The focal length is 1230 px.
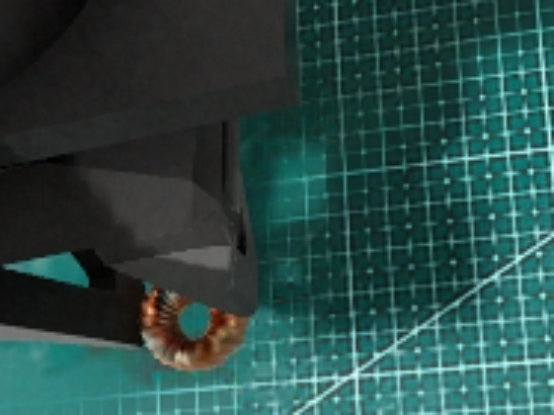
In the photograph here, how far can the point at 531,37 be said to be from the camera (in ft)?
0.972

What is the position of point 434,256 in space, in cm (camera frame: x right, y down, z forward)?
(3.7, 1.2, 29.0)

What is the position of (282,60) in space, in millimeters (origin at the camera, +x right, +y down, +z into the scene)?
(1, -17, 144)

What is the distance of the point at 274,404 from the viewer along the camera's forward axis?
0.957ft

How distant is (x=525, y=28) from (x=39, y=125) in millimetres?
175

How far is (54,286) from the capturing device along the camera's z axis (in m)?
0.219

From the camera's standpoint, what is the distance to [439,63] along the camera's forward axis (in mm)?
301

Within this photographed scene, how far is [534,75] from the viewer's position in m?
0.294

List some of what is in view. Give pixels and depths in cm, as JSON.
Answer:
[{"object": "copper coil", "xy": [229, 336], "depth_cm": 24.4}]

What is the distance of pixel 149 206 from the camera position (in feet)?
0.549

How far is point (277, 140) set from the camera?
30.8 cm

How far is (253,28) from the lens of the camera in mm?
148
